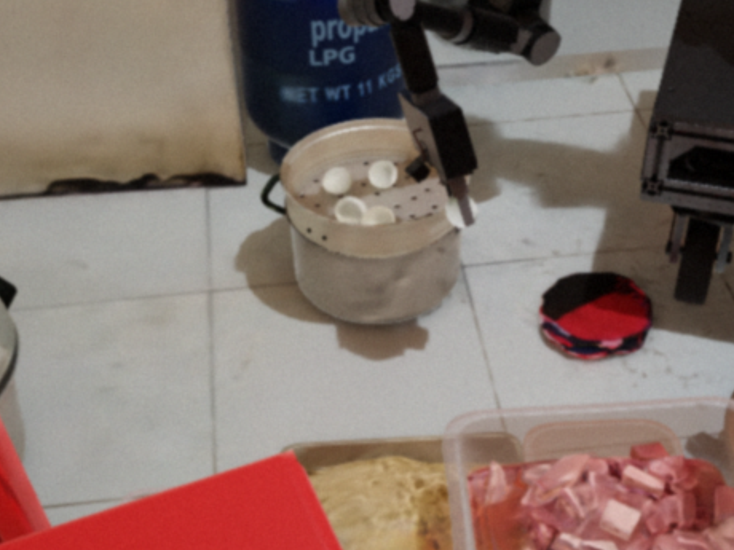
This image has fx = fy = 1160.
> Do you think the spot at (672, 510) or the spot at (297, 23) is closer to the camera?
Of the spot at (672, 510) and the spot at (297, 23), the one in front from the camera's view is the spot at (672, 510).
> Quick one: the spot at (696, 134) nearer the lens than the spot at (331, 187)?
yep
> How far is the steel pot @ (428, 276) from where the picture was taken (m)?
The image puts the steel pot @ (428, 276) at a depth of 1.73 metres.
> the spot at (337, 314) further than 1 metre from cam
yep
